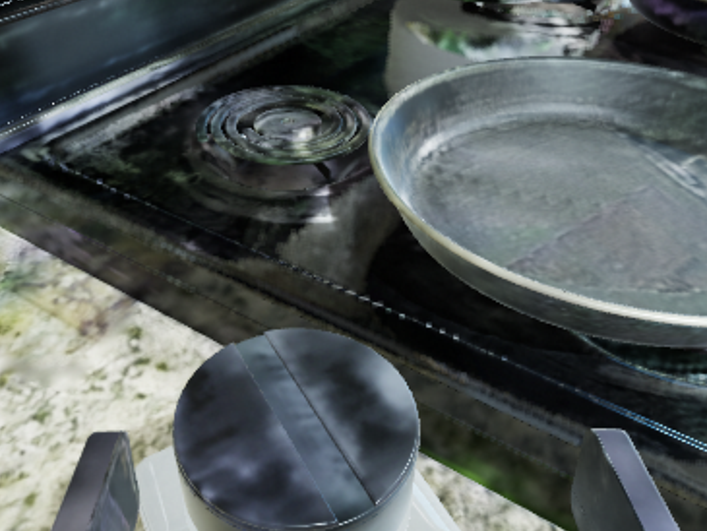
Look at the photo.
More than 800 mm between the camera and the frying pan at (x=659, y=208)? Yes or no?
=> No.
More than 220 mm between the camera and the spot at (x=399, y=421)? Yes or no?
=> No.
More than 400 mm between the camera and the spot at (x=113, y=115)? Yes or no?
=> Yes.
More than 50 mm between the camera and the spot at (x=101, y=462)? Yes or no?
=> Yes.
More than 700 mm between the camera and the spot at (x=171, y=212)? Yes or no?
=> No.
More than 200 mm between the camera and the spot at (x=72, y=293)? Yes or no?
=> Yes.
